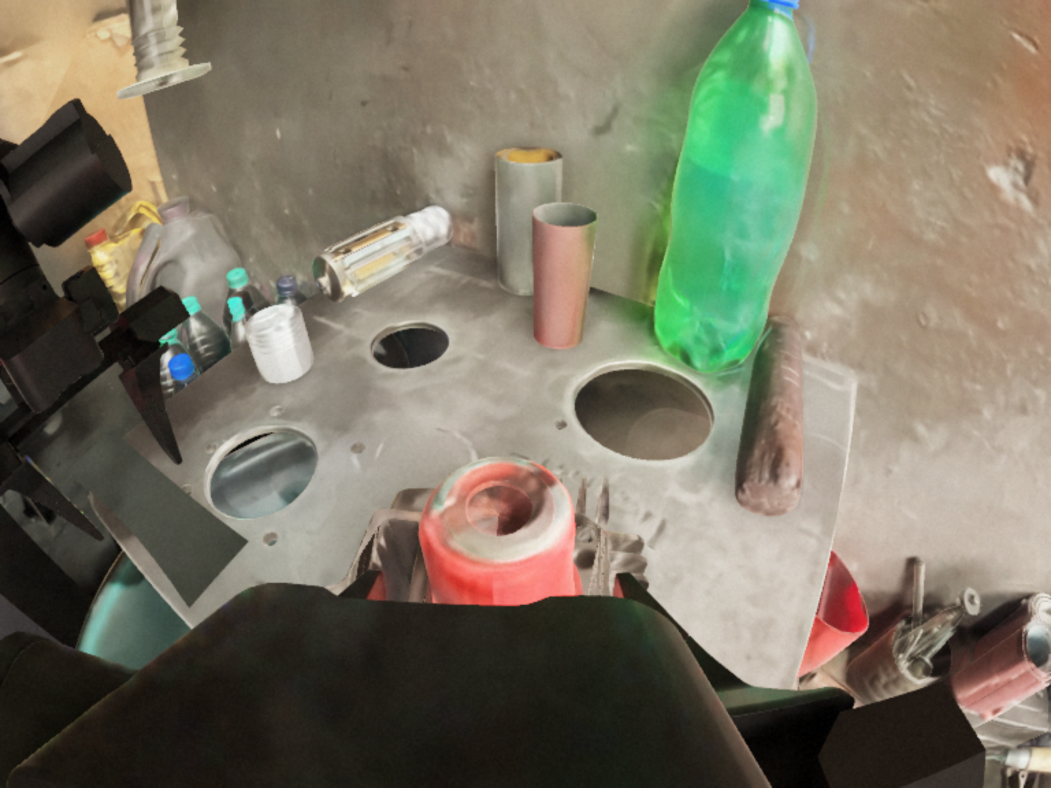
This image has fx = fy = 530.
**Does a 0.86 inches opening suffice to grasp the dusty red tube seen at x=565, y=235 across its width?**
no

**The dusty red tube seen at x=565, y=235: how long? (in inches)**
about 4.2 inches

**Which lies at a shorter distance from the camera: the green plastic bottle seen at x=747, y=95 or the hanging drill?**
the hanging drill

